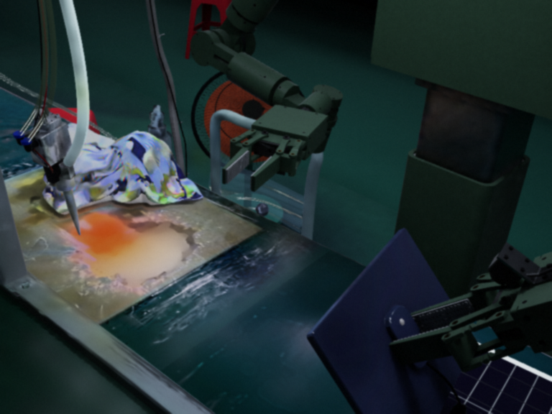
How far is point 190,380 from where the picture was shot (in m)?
0.729

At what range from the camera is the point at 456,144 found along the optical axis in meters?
0.896

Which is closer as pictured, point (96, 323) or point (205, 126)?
point (96, 323)

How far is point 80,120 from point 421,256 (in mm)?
441

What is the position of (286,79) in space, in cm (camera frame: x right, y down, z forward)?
(2.0, -24.3, 117.1)

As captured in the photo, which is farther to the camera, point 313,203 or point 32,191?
point 313,203

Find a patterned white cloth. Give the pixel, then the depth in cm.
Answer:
[114, 174], 106.4 cm

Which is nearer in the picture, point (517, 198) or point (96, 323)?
point (96, 323)

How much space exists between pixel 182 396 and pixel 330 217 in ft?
5.802

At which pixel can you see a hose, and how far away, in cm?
(172, 114), 143.9 cm

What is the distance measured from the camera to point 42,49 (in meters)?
0.715

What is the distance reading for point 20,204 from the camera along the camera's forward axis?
1043 millimetres

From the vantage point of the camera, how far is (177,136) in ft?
4.813

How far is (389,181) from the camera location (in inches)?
106.58

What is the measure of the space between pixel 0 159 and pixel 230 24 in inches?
20.55

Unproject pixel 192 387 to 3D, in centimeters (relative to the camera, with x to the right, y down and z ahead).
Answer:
(-9.7, 21.1, 72.0)

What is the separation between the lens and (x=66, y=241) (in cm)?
95.6

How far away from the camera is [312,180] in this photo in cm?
134.8

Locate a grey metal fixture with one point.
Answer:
(50, 149)

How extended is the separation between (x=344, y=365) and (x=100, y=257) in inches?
20.21
